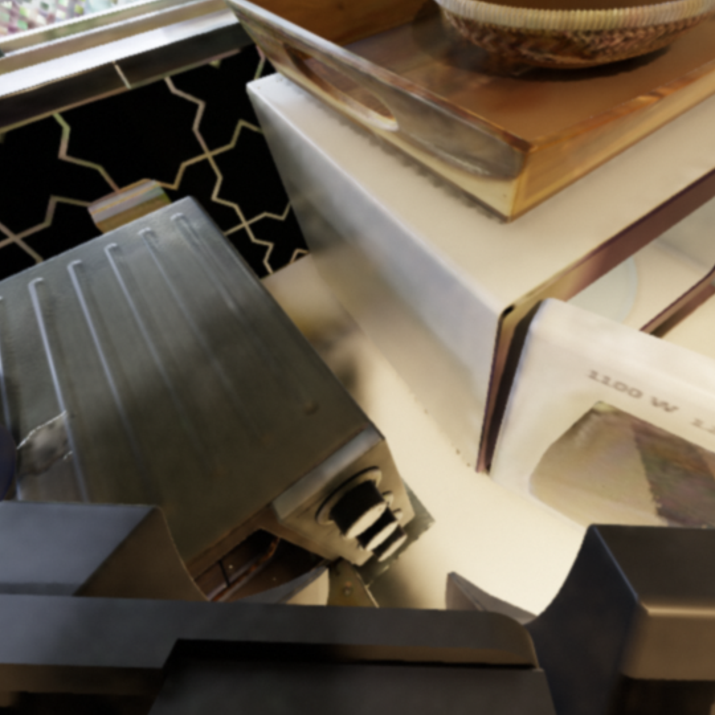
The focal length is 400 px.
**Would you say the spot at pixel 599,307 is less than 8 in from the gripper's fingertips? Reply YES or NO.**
NO

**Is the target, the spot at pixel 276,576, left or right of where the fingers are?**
Left

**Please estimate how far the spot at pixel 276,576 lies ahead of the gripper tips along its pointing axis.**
6.1 in

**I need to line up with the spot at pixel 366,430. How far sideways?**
0.7 in left

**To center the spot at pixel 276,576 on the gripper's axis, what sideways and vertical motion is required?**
4.3 in left / 7.2 in down

